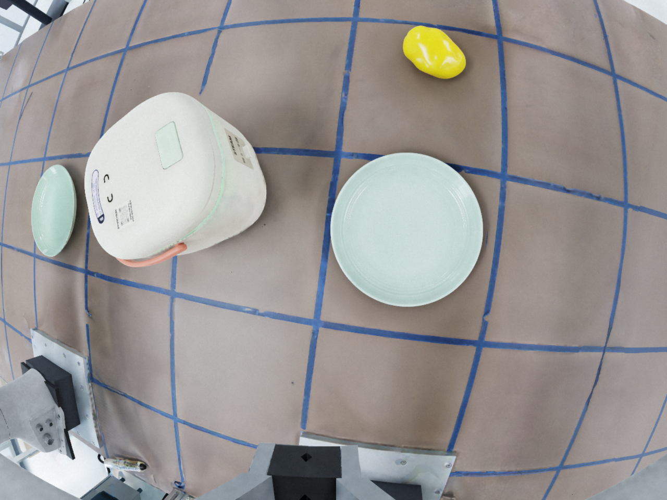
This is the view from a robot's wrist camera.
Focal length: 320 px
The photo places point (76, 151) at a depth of 52.2 cm.
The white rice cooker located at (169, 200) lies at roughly 27.5 cm from the camera.
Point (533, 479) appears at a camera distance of 39.9 cm.
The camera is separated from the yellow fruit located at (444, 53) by 36.1 cm.
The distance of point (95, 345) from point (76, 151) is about 41.7 cm.
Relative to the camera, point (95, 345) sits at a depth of 52.4 cm.
